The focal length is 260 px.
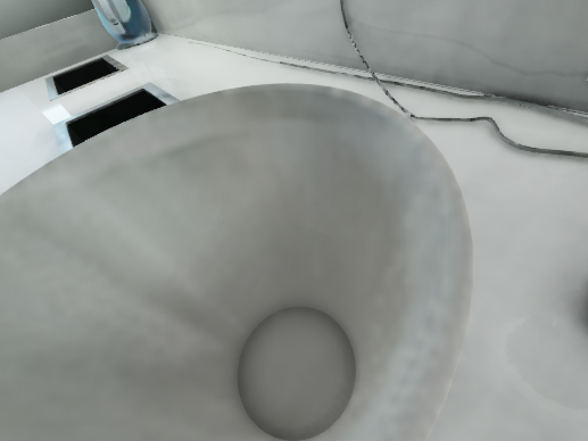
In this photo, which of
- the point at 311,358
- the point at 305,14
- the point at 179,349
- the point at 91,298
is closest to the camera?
the point at 91,298

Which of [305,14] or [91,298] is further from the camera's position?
[305,14]

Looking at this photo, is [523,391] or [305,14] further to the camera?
[305,14]

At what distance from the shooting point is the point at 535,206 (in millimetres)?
159

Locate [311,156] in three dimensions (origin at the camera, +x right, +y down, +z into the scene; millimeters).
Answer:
(5, -18, 73)

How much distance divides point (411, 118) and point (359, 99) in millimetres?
238

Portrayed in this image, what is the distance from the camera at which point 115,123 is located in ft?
1.683

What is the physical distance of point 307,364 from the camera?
11.9 cm

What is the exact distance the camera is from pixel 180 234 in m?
0.091

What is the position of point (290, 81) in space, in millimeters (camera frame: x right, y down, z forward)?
(-4, -201, 383)

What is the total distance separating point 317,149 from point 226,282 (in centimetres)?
7.3

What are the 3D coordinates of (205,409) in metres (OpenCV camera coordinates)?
(-0.031, 0.067, 0.087)

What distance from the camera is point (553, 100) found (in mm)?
217

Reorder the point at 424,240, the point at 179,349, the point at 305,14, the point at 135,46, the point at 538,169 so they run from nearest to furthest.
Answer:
the point at 424,240 < the point at 179,349 < the point at 538,169 < the point at 305,14 < the point at 135,46

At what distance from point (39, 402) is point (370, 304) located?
76 mm

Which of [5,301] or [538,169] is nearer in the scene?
[5,301]

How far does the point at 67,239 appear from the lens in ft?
0.215

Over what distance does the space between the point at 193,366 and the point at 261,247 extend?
0.170ft

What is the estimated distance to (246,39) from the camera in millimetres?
529

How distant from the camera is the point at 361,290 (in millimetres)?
84

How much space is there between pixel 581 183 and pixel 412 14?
0.222m

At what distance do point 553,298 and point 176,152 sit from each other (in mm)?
179

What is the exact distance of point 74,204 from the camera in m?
0.067
